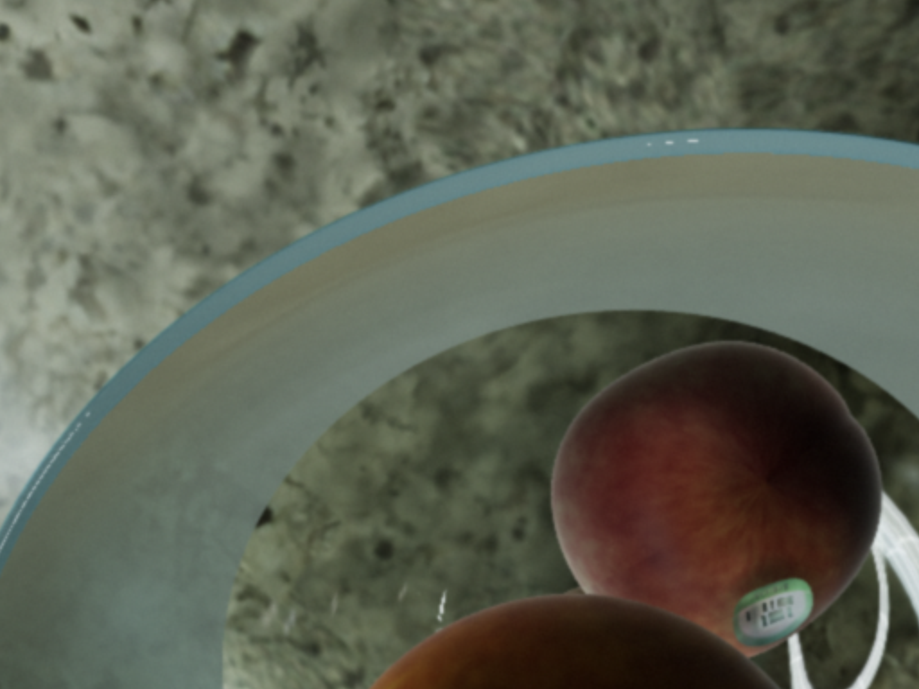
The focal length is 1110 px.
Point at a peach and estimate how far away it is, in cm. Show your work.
Location: (788, 521)
Endpoints: (569, 427), (871, 545)
Apparent span = √((871 - 569)² + (545 - 427)²) = 324 px
True span ≈ 6.5 cm
Depth = focal length × true span / apparent span = 1110 × 6.5 / 324 = 22.3 cm
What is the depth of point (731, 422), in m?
0.218
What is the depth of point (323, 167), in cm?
27.9
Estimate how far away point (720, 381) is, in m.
0.223
